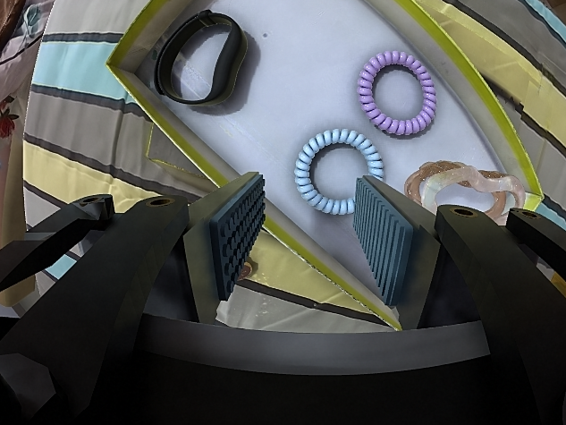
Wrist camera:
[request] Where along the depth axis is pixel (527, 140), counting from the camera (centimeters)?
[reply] 14.4
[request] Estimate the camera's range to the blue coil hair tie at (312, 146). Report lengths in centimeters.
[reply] 15.4
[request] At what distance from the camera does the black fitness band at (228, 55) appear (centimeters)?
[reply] 13.3
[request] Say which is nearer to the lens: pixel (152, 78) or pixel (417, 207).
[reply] pixel (417, 207)
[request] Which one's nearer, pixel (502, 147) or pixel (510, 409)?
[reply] pixel (510, 409)
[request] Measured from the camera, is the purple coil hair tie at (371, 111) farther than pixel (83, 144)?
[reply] No.
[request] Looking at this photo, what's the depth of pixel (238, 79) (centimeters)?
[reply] 15.5
